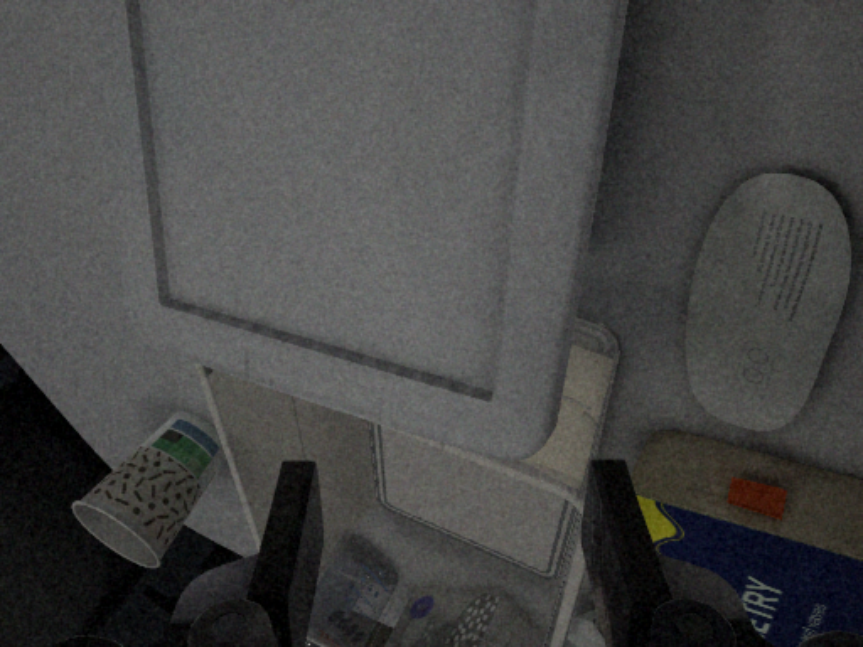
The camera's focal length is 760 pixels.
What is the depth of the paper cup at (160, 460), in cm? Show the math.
Physical span ≈ 13.4 cm
Endpoints: (108, 547), (190, 413)
Span in pixels = √((190 − 108)² + (547 − 413)²) = 157 px
Distance from the camera = focal length × physical span ÷ span in pixels = 760 × 13.4 ÷ 157 = 64.9 cm
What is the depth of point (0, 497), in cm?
144.6
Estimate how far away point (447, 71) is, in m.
0.24
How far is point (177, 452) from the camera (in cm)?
65.1
